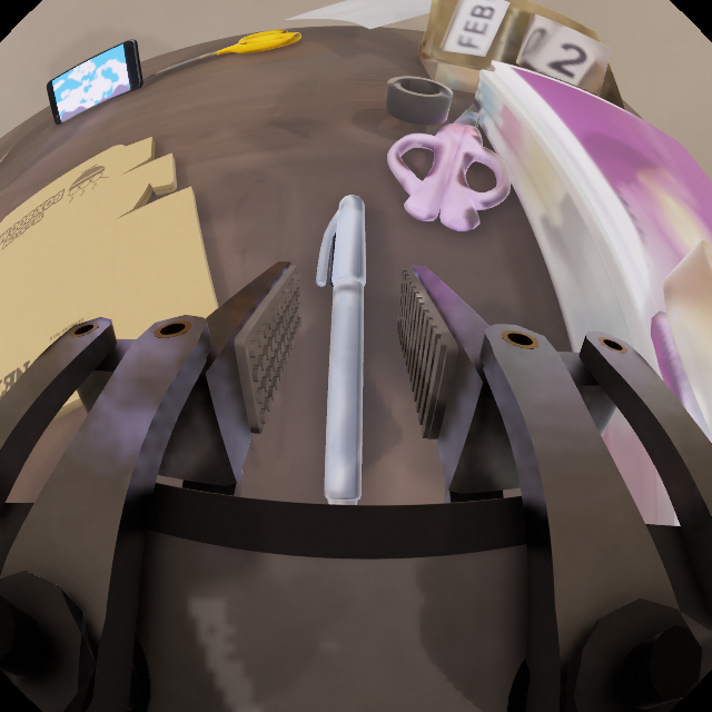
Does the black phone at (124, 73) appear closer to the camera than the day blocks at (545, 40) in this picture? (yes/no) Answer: no
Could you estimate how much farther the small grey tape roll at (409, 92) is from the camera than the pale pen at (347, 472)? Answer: Looks like 51 millimetres.
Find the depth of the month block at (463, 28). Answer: 174 millimetres from the camera.
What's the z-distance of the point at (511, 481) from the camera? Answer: The point at (511, 481) sits about 52 millimetres away.
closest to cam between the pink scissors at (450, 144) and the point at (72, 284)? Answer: That would be the point at (72, 284).
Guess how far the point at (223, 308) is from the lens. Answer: Around 63 millimetres.
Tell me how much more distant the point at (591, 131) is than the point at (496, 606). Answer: 115 millimetres.
